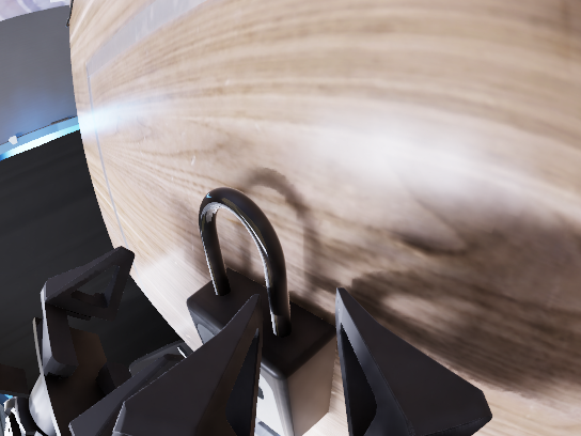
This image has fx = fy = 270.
Which one's closer to my fingers, point (179, 202) or point (208, 294)? Answer: When point (179, 202) and point (208, 294) are compared by distance to the fingertips, the closer is point (208, 294).
